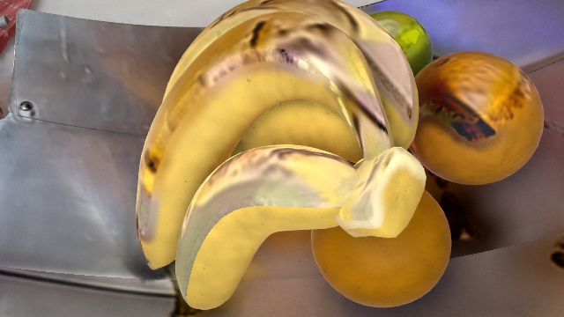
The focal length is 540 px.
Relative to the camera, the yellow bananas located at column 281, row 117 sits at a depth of 24 cm.
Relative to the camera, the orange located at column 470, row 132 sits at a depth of 24 cm.
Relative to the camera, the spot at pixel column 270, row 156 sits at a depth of 20 cm.
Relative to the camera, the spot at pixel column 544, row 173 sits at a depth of 27 cm.
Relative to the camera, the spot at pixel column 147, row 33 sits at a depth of 39 cm.
